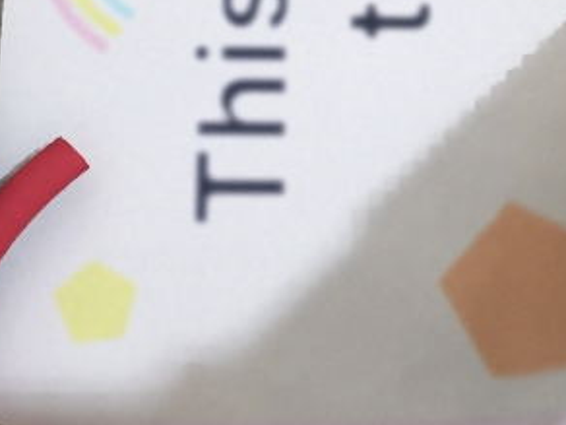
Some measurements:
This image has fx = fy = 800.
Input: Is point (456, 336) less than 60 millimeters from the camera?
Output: No
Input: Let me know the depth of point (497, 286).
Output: 93 millimeters
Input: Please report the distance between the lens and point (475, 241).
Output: 93 millimeters
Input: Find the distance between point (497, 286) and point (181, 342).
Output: 37 millimeters
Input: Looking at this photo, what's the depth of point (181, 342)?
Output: 92 millimeters
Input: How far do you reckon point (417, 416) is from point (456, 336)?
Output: 10 millimeters
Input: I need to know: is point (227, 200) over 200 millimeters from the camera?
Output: No
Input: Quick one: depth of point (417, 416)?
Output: 91 millimeters
